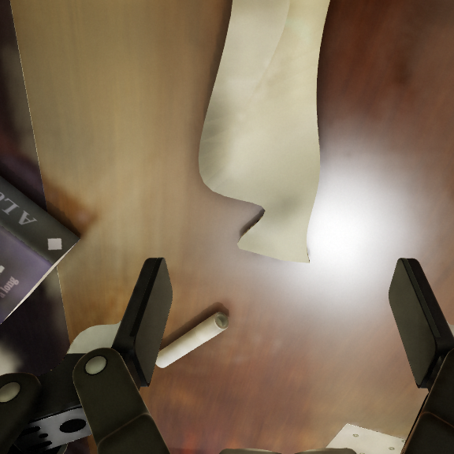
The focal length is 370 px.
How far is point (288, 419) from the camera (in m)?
0.356
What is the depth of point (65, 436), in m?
0.096
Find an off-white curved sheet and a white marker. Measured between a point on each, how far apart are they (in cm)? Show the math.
Off-white curved sheet: pixel (243, 150), depth ≈ 18.4 cm
White marker: pixel (192, 343), depth ≈ 28.2 cm
Gap across the image ≈ 13.4 cm
Depth gap = 28.2 - 18.4 = 9.8 cm
Total distance = sqrt(gap across the image^2 + depth gap^2) = sqrt(13.4^2 + 9.8^2) = 16.6 cm
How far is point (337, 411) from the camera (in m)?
0.333
